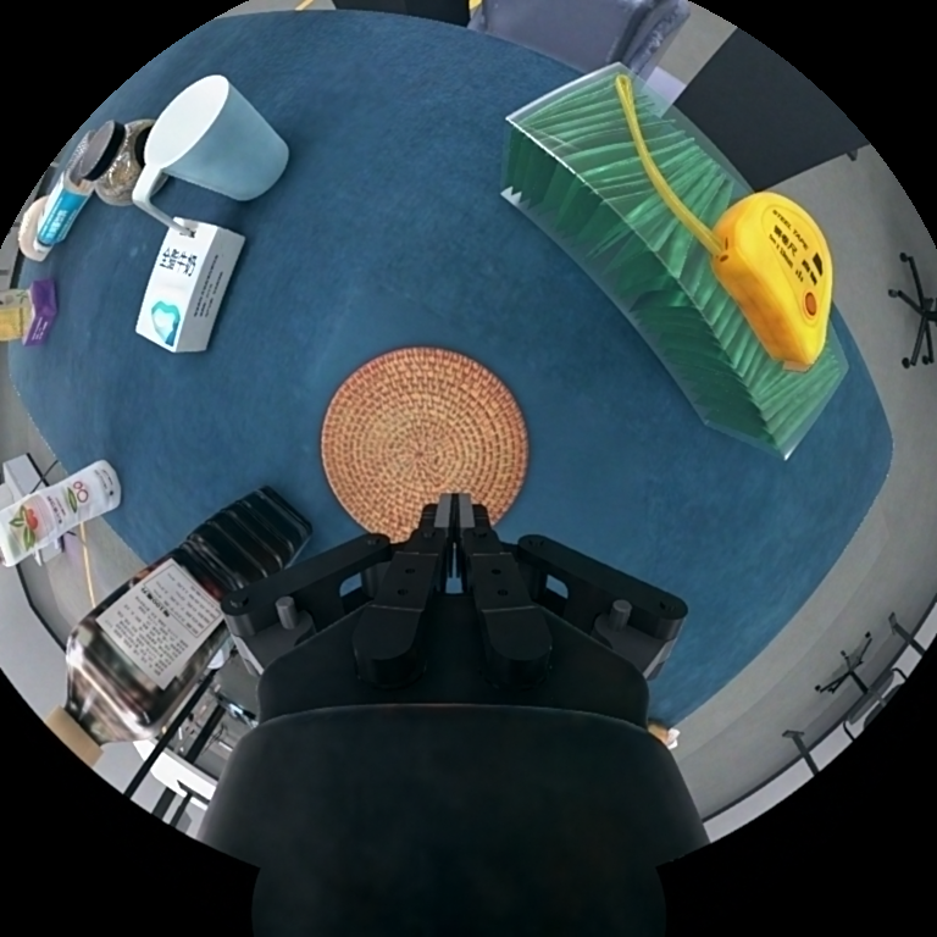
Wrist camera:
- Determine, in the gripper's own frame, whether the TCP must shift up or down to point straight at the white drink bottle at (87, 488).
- down
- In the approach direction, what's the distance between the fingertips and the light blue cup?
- 0.048 m
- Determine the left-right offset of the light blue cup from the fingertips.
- 0.146 m left
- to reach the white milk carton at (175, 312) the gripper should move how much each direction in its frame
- 0.221 m left; 0.126 m up; 0.084 m forward
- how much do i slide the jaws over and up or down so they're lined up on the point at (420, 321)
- 0.025 m left; 0.096 m up
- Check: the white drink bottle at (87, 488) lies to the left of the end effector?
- yep
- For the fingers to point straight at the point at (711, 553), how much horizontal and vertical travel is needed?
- 0.242 m right; 0.093 m down
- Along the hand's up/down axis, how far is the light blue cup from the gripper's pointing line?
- 0.244 m up
